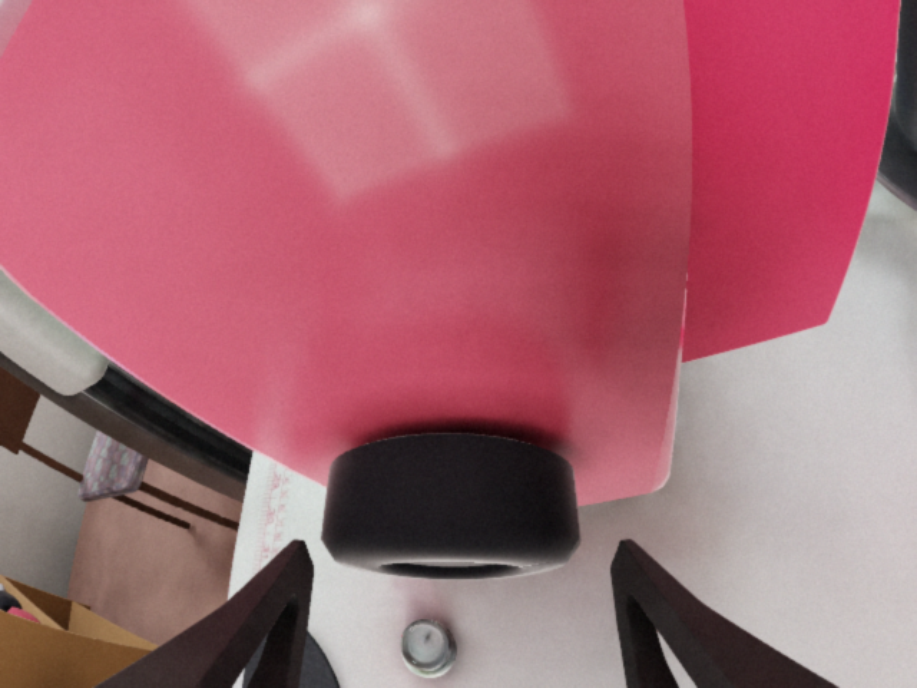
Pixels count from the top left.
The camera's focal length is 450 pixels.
Input: How far to go forward till I'm level with the spot at pixel x=890, y=155 (mm)? Return JSON.
Output: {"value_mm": 59}
Input: How far to go forward till I'm level with the small metal cylinder (mm)? Return JSON.
Output: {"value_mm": 31}
Input: How far to go forward till I'm level with the spot at pixel x=178, y=371 (mm)? Return JSON.
Output: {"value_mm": 9}
Input: How far to go forward till I'm level with the spot at pixel x=20, y=349 (mm)? Return JSON.
Output: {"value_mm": 148}
Input: Left/right offset of the small metal cylinder with respect to the end effector (mm)? Return JSON. Count left as positive.
Output: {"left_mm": 19}
